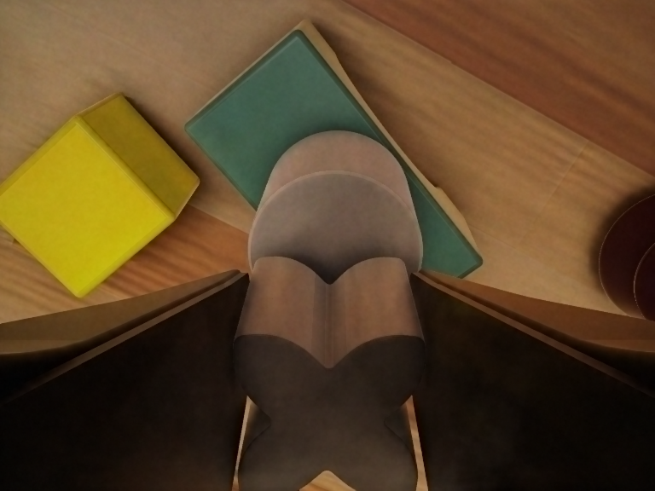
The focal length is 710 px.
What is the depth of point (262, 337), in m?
0.09
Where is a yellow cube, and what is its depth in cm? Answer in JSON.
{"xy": [118, 191], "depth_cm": 14.5}
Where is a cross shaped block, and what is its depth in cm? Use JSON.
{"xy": [307, 352], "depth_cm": 8.7}
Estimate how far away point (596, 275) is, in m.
0.18
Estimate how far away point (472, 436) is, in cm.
6.6
